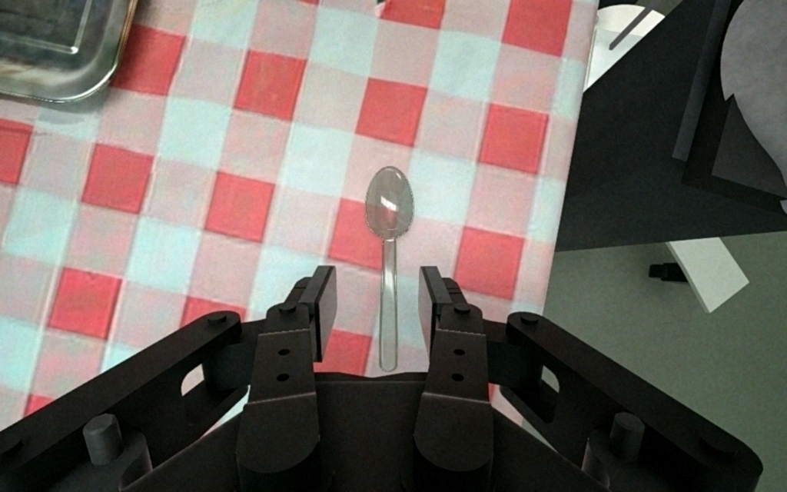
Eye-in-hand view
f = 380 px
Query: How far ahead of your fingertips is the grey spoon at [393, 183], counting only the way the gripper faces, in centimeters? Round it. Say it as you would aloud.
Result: ten centimetres
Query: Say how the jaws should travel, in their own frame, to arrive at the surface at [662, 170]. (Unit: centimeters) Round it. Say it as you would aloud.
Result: twenty centimetres right, then three centimetres up, then twelve centimetres forward
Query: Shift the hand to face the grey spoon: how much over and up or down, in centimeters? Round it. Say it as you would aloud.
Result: one centimetre right, then three centimetres up
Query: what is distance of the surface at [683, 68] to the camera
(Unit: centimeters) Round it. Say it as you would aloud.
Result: twenty-six centimetres
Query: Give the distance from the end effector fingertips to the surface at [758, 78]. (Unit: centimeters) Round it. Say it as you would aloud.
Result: twenty-four centimetres
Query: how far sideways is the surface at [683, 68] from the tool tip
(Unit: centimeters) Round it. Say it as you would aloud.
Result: twenty-one centimetres right
